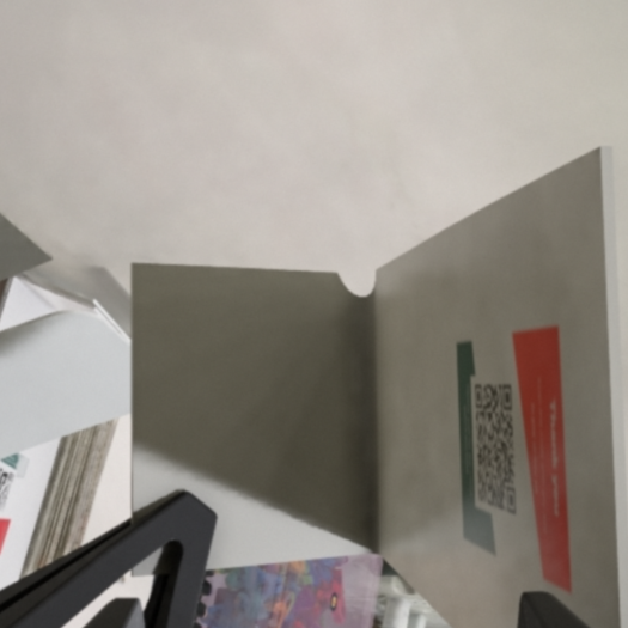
Prompt: what is distance between the folded qr stand at (495, 318) and the spot at pixel (14, 415)
Response: 35.6 centimeters

Prompt: What's nearer the camera in this picture, the spot at pixel (394, 584) or the spot at pixel (579, 443)?
Response: the spot at pixel (579, 443)

Prompt: Compared with the spot at pixel (56, 377), is the folded qr stand at (495, 318) closer to the camera? Answer yes or no.
Response: yes

Prompt: Give me the range from the camera to the spot at pixel (269, 314).
Response: 34.4 centimeters

Prompt: Quick one: depth of the spot at pixel (331, 505)?
Response: 35.1 centimeters

Prompt: How far away does the spot at pixel (14, 415) sit from the point where this was shot?
Response: 50.9 centimeters

Prompt: Need depth of the spot at pixel (275, 348) from the camera.
Response: 34.4 centimeters

Prompt: How far is it from the spot at pixel (275, 348) over to the spot at pixel (579, 443)?
Response: 18.4 centimeters

